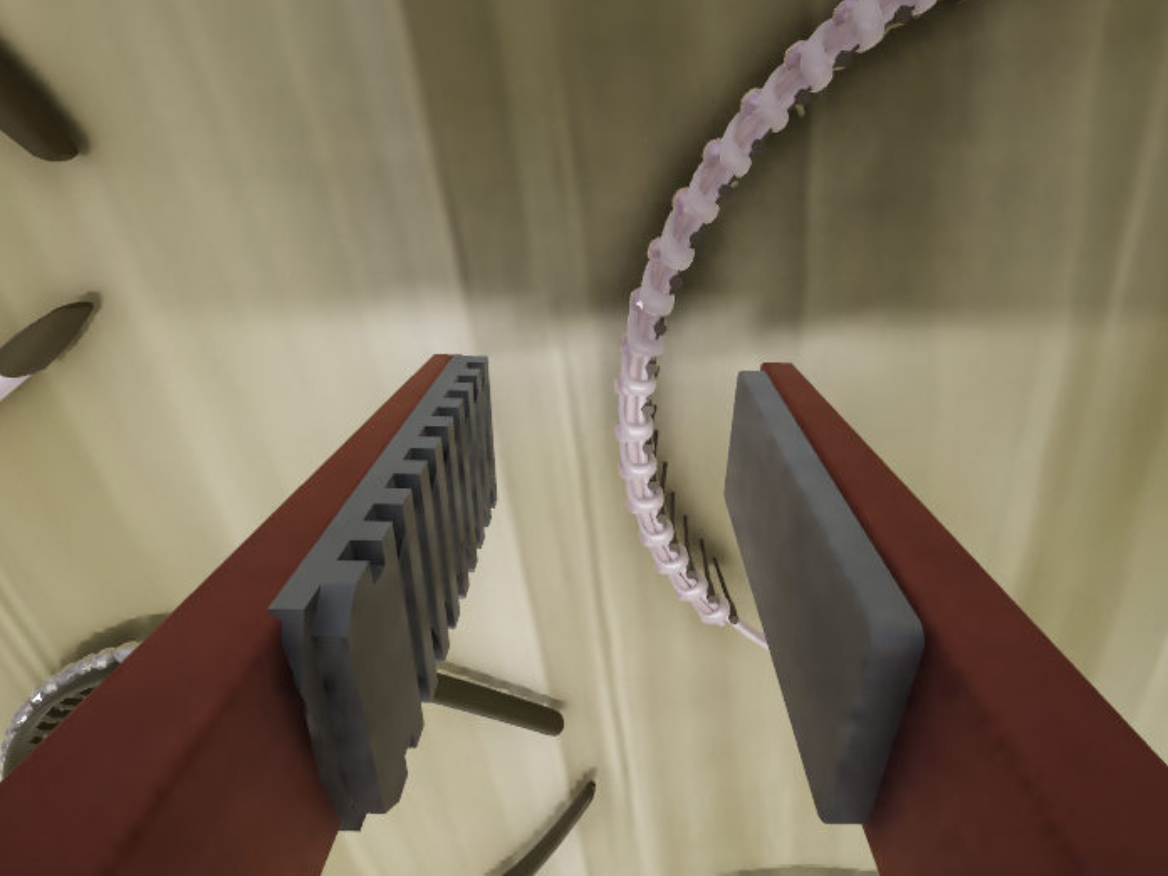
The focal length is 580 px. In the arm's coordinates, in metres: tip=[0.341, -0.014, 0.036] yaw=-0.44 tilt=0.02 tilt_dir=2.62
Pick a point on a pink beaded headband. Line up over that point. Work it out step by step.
Pink beaded headband: at (710, 182)
Where the gripper would land: (617, 343)
Error right in the picture ≈ 0.013 m
Error up in the picture ≈ 0.029 m
Picture right, in the arm's axes = (cos(yaw), sin(yaw)) = (cos(-0.44), sin(-0.44)) = (0.905, -0.426)
Picture up, in the arm's axes = (-sin(yaw), cos(yaw)) = (0.426, 0.905)
Move = error right × picture right + error up × picture up = 0.013 × (0.905, -0.426) + 0.029 × (0.426, 0.905) = (0.024, 0.021) m
Target = tip + move = (0.341, -0.014) + (0.024, 0.021) = (0.365, 0.007) m
Distance to move = √(0.024² + 0.021²) = 0.032 m
Lined up already (within 0.02 m)? 0.032 ≥ 0.02, so no
